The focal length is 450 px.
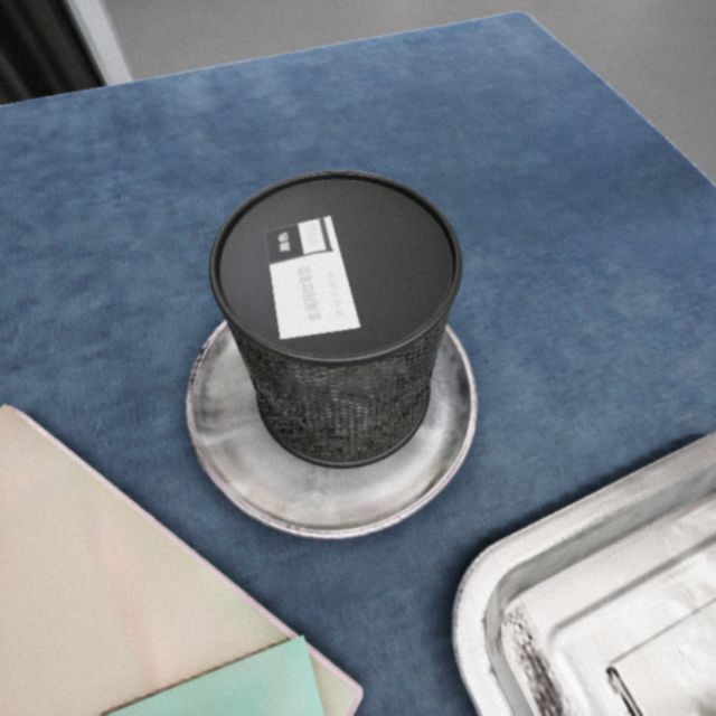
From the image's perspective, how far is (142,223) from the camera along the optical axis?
292mm

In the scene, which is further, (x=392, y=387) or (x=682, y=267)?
(x=682, y=267)

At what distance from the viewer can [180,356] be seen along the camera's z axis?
0.793 ft

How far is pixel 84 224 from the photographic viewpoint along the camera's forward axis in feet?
0.955

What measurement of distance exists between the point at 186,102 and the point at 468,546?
37.8 cm

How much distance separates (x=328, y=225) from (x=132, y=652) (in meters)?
0.170

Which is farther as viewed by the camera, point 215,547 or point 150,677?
point 215,547

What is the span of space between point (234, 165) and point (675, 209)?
0.303 meters

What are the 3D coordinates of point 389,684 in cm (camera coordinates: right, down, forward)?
(1.2, 12.3, 17.0)

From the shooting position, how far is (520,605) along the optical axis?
7.19 inches

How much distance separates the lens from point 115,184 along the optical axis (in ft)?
1.019

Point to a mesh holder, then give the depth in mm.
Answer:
(377, 252), 150 mm

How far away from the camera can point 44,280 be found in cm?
26.8

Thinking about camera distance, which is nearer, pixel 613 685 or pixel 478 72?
pixel 613 685

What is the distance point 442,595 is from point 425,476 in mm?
48

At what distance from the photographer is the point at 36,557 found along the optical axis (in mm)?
181

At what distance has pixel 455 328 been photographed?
9.90 inches

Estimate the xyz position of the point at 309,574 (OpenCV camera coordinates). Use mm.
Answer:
(-20, 91, 189)
